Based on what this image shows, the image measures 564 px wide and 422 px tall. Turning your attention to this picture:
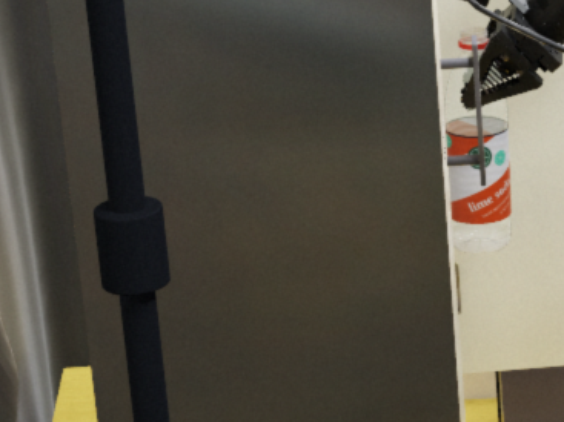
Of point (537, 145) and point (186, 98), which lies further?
point (537, 145)

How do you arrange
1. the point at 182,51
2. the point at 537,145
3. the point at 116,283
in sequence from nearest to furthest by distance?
the point at 116,283 → the point at 182,51 → the point at 537,145

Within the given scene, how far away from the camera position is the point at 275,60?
2.146 meters

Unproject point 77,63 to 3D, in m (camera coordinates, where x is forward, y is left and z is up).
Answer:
(2.149, 0.170, 0.123)

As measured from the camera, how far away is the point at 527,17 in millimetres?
2484

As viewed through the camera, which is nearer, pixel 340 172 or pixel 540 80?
pixel 340 172

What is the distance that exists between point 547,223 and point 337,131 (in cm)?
63.3

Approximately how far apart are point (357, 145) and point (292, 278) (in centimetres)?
13.3

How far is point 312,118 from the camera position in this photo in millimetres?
2164

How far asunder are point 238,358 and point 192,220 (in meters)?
0.134

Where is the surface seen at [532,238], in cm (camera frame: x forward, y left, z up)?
(275.5, -26.7, -2.9)

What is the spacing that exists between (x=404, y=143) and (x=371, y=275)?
123 millimetres

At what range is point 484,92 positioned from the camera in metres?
2.506

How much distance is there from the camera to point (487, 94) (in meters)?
2.499

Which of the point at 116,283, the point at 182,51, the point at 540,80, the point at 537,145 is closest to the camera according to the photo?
the point at 116,283

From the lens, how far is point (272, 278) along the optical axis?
7.266ft

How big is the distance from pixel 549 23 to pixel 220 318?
0.481m

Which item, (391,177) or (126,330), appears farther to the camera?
(391,177)

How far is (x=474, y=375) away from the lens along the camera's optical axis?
3.062m

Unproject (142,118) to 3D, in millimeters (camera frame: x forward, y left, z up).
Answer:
(2166, 117, 77)

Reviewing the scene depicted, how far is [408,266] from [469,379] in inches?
34.48

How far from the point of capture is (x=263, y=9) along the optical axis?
83.91 inches

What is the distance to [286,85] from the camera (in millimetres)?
2154
